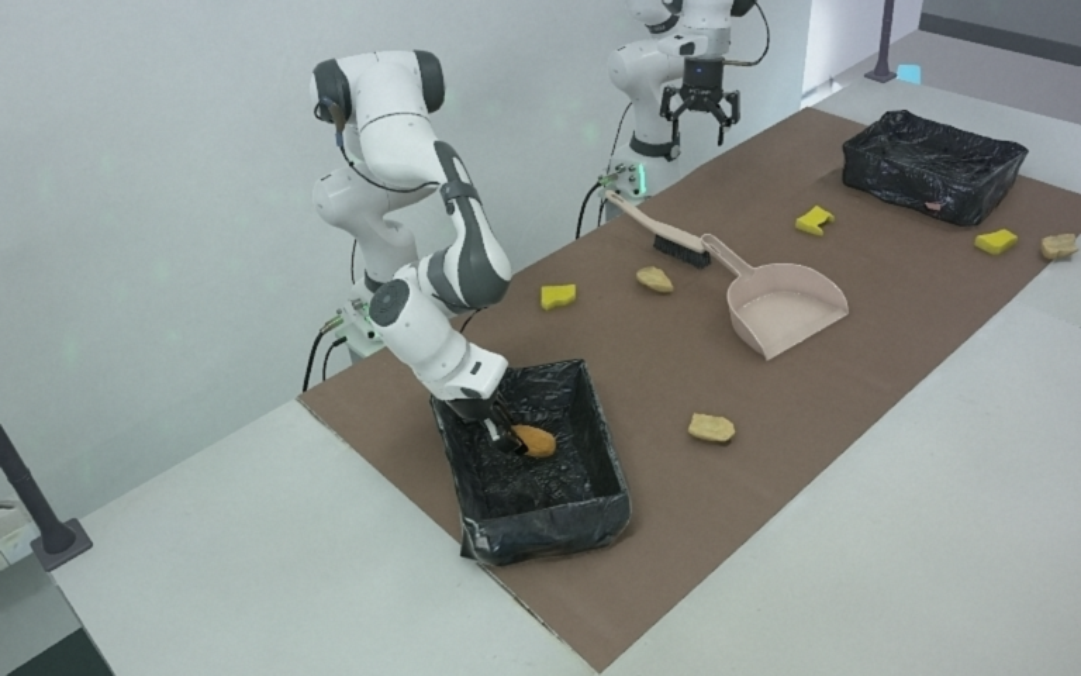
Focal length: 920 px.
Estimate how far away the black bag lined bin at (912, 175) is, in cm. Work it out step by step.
Real size ≈ 36.8 cm
Edges: (844, 142), (1010, 190)
Size in pixels = sqrt((1010 - 844)^2 + (190 - 142)^2) = 173 px
Depth = focal length * real size / size in pixels = 920 * 36.8 / 173 = 195.7 cm
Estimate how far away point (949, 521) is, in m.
1.366
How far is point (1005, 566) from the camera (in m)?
1.297
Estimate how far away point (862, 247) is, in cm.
194.0
